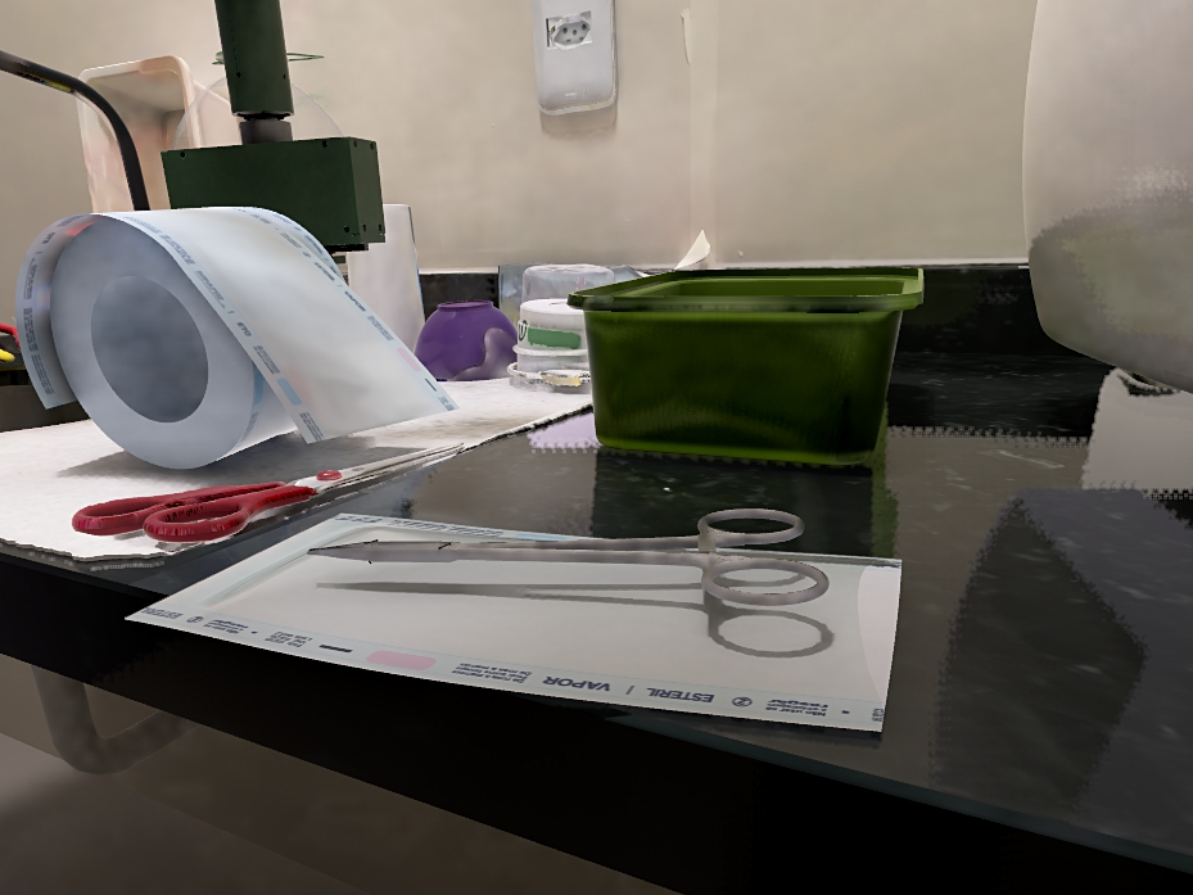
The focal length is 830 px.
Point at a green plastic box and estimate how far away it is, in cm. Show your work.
Position in the image: (701, 365)
Endpoints: (588, 365), (892, 365)
Apparent size = 892 − 588 = 304 px
Real size ≈ 12.9 cm
Depth = focal length × real size / apparent size = 830 × 12.9 / 304 = 35.2 cm
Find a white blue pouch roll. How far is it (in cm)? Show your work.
Position in the image: (208, 310)
Endpoints: (25, 364), (356, 294)
Apparent size = √((356 − 25)² + (364 − 294)²) = 338 px
Real size ≈ 18.1 cm
Depth = focal length × real size / apparent size = 830 × 18.1 / 338 = 44.4 cm
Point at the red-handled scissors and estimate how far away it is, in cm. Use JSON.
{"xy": [203, 503], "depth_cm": 34.9}
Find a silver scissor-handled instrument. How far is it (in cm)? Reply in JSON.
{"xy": [519, 552], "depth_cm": 23.1}
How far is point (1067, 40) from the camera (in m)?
0.334
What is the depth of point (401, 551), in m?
0.237
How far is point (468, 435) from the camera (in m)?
0.519
